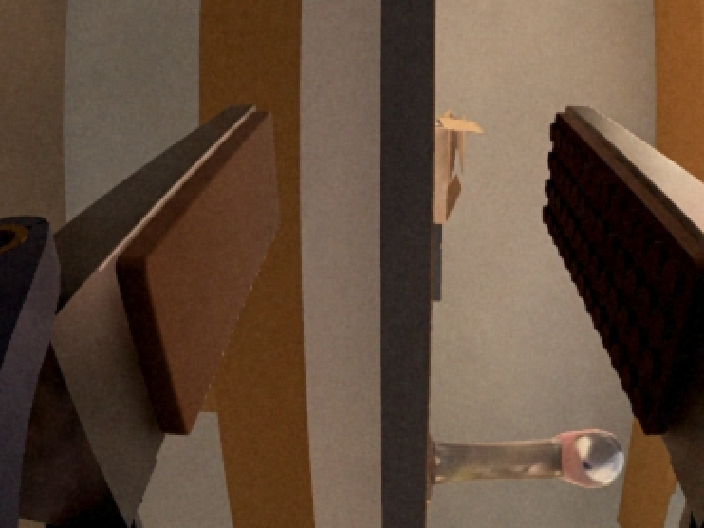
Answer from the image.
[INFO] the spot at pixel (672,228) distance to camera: 2.0 in
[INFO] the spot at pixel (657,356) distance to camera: 2.0 in
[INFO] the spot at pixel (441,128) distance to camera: 19.9 in
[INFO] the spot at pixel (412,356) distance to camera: 5.2 in
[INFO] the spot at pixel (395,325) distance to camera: 5.2 in
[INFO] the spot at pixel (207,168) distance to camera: 2.7 in
